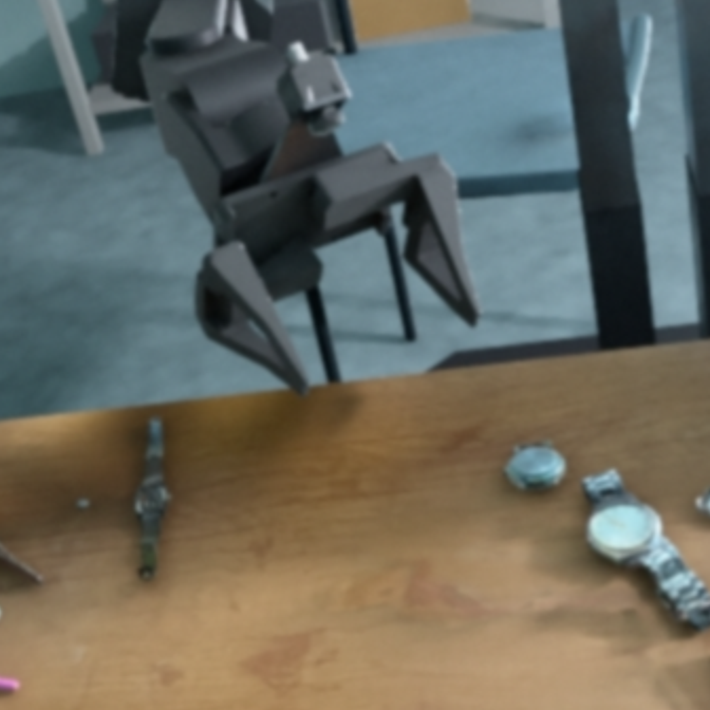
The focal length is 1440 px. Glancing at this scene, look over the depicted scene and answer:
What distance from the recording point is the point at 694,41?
1.128 meters

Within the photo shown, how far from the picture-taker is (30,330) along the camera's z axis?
248.4 centimetres

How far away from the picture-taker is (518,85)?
1760mm

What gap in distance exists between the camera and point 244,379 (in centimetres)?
222.0

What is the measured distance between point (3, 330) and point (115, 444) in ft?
5.731

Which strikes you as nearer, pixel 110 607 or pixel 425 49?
pixel 110 607

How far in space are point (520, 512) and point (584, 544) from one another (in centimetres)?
4.0

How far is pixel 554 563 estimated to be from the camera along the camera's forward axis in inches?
26.53

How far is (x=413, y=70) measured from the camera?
6.123 ft

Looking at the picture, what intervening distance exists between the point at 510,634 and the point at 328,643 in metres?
0.083

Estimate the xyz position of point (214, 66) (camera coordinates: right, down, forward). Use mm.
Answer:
(-76, -157, 776)

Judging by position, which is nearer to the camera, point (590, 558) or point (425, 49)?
point (590, 558)

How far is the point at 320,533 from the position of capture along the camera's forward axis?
725 mm

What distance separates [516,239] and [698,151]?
123.3 centimetres

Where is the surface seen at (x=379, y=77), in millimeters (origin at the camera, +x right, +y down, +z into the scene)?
(32, -363, 1871)

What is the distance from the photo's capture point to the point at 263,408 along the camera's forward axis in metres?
0.827
